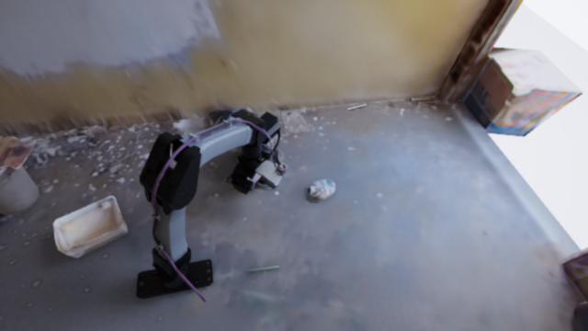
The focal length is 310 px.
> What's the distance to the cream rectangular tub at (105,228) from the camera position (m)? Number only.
0.914
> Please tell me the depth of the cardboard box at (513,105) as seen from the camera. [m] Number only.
1.264
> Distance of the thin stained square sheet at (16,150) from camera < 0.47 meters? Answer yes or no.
No
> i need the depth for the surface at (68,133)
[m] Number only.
1.123
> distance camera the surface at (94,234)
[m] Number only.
0.903
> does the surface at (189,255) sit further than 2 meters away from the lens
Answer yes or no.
No
